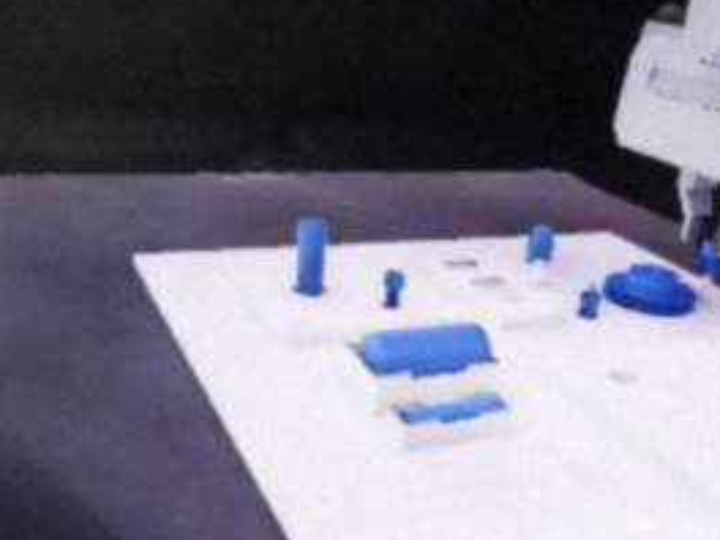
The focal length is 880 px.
(1) Estimate the camera's range to the white task board at pixel (399, 530). (in cm)
Solution: 31.8 cm
(2) Guess how far the large blue gear at pixel (655, 282) is from the lens. (in cm)
Solution: 55.7 cm
(3) Which is more close to camera, the surface at (252, 64) or the surface at (132, 255)?
Solution: The surface at (132, 255)
(4) Is it the case that the surface at (364, 88) is closer to the camera than the surface at (631, 426)? Return a boolean.
Solution: False
(5) is the surface at (25, 315) more distant from the lens than the surface at (293, 429)
Return a boolean.
Solution: True
(6) Where along the depth axis is the surface at (268, 216), counting from the camera? (in cm)
Solution: 71.4 cm
(7) What is the true 3D distance from the white task board at pixel (399, 530) to the large blue gear at pixel (655, 282)? (in cm)
Solution: 31.2 cm
